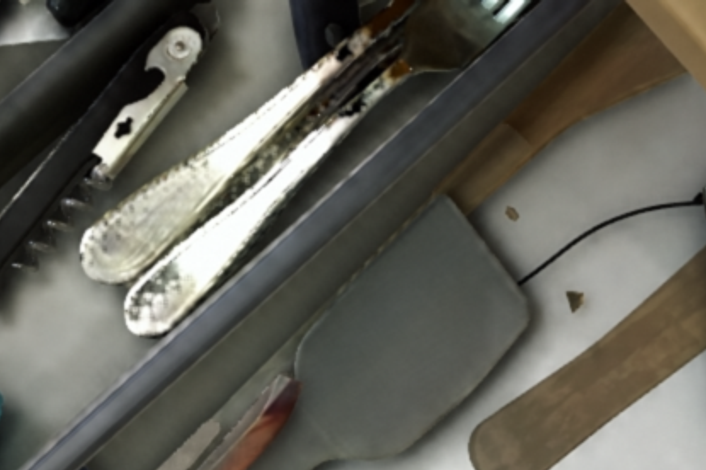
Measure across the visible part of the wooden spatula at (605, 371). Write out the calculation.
Physical size ≈ 2.4 cm
Opposite edges: (587, 349), (632, 404)
Apparent size = sqrt((632 - 587)^2 + (404 - 349)^2) = 71 px
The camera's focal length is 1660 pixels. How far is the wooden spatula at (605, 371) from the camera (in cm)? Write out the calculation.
Distance = focal length * physical size / apparent size = 1660 * 2.4 / 71 = 56.1 cm
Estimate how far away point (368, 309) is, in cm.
57.0
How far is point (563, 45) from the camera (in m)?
0.584
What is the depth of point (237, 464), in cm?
57.0
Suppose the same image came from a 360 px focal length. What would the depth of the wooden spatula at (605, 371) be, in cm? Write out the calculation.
Distance = focal length * physical size / apparent size = 360 * 2.4 / 71 = 12.2 cm
